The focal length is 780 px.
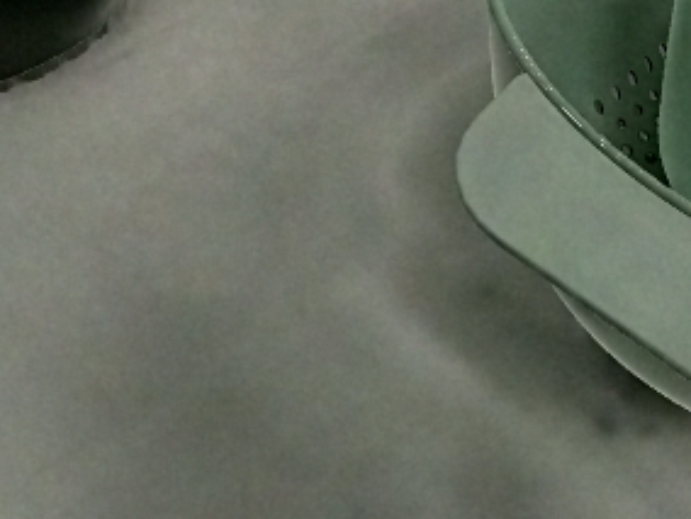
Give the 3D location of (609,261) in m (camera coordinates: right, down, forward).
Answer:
(0.039, 0.000, 0.109)

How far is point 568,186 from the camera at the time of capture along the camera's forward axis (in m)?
0.12

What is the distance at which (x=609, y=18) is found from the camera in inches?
9.38

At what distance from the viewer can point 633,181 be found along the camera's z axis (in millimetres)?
118

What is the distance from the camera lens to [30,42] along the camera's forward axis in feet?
0.95

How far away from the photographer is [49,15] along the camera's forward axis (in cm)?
28.8

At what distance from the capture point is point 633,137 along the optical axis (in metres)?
0.24

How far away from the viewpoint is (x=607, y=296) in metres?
0.11

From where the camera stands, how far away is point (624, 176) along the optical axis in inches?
4.67

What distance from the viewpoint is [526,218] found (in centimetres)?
11.6
